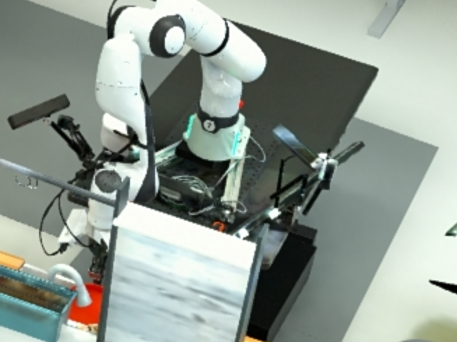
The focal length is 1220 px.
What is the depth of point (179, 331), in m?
2.967
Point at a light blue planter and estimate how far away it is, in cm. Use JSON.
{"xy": [25, 299], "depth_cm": 299.4}
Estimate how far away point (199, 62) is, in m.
4.066
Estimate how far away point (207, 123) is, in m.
3.436
